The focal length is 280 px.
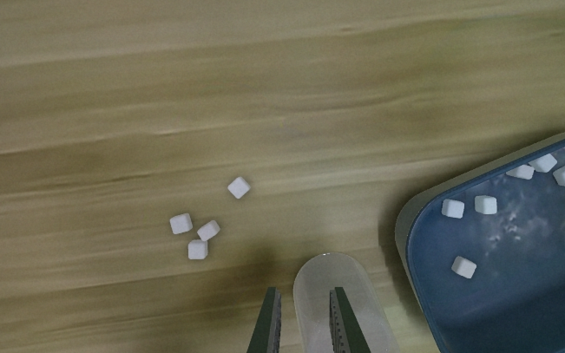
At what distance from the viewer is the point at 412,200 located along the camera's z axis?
255mm

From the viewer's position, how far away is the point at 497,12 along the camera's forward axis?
0.26 meters

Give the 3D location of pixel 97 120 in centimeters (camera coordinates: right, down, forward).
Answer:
(-17.8, -5.5, 27.6)

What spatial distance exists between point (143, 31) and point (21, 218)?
0.22 meters

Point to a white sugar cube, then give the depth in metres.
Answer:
[463, 265], 0.265 metres

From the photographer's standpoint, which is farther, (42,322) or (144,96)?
(42,322)

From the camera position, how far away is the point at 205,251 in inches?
10.77

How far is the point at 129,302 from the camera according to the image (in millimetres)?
292

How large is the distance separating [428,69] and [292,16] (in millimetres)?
144

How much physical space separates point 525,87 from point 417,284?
229mm

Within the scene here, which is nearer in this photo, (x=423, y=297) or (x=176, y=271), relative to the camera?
(x=423, y=297)

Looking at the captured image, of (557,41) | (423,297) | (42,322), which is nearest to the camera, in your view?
(423,297)

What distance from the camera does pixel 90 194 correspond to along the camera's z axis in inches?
11.13

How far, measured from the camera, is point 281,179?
0.908ft

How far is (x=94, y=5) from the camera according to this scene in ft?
0.87

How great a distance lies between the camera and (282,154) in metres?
0.28

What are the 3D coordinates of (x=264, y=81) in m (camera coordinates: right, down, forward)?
(-0.017, -0.094, 0.268)

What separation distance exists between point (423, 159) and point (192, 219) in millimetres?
241
